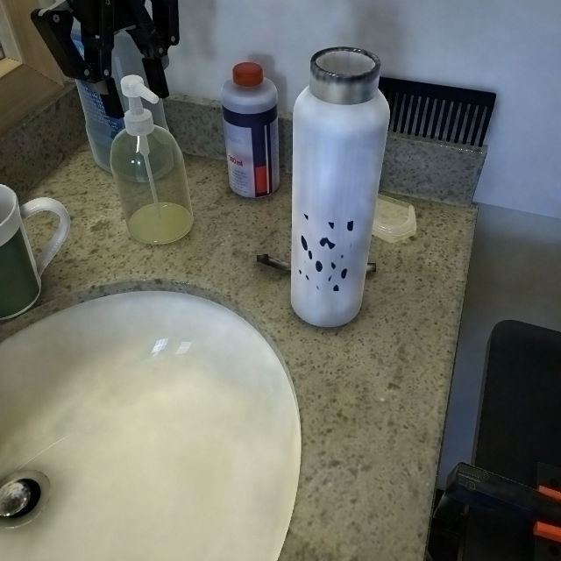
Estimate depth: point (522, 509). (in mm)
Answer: 371 millimeters
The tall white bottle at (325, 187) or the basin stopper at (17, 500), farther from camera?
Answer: the basin stopper
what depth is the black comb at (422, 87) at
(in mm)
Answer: 601 millimeters
